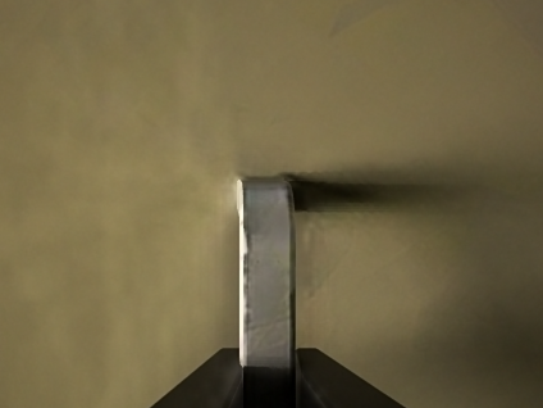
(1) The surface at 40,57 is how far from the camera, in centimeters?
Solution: About 15.4 centimeters.
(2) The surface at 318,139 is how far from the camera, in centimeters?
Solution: About 15.8 centimeters.
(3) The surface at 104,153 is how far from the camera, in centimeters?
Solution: About 15.5 centimeters.
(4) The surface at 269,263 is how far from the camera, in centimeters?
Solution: About 12.8 centimeters.
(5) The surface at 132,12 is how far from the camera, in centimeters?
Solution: About 15.5 centimeters.
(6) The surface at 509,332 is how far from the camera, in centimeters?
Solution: About 16.2 centimeters.
